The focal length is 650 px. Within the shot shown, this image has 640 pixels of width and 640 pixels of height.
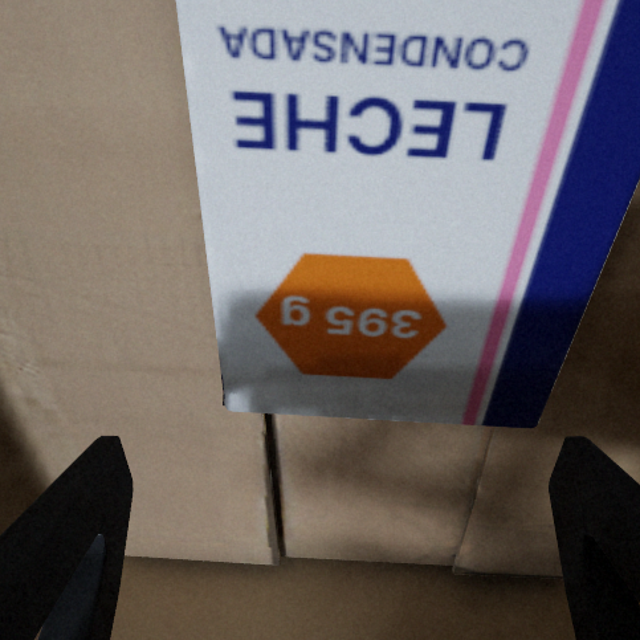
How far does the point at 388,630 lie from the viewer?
23.8 cm

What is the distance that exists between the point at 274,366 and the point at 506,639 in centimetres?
17.8

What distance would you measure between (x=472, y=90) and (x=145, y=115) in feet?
0.233

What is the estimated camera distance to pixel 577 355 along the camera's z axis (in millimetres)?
165

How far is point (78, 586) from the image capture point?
9.6 cm

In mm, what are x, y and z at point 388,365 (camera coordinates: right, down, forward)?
(12, 8, 115)

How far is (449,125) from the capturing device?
83 millimetres

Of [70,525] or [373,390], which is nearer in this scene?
[70,525]

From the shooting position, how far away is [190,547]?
0.810ft

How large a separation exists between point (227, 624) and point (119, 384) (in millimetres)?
112

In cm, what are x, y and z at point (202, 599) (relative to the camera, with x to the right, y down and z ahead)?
(-4.5, 10.6, 24.5)

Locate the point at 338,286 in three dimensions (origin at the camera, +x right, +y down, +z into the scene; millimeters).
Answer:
(3, -5, 103)

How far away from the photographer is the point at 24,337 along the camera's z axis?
0.563 feet

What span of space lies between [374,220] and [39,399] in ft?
0.449

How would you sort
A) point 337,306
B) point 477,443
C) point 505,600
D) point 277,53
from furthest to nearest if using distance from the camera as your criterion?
point 505,600, point 477,443, point 337,306, point 277,53

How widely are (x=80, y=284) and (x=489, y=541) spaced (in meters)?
0.165

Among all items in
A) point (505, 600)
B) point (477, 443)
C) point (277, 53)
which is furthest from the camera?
point (505, 600)

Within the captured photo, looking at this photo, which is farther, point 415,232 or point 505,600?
point 505,600

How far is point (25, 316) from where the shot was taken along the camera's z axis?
0.166 metres

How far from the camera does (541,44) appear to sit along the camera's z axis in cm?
7.6

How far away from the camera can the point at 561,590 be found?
0.249 meters

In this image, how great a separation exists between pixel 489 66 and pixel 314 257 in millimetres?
37

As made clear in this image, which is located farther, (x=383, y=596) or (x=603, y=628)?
(x=383, y=596)
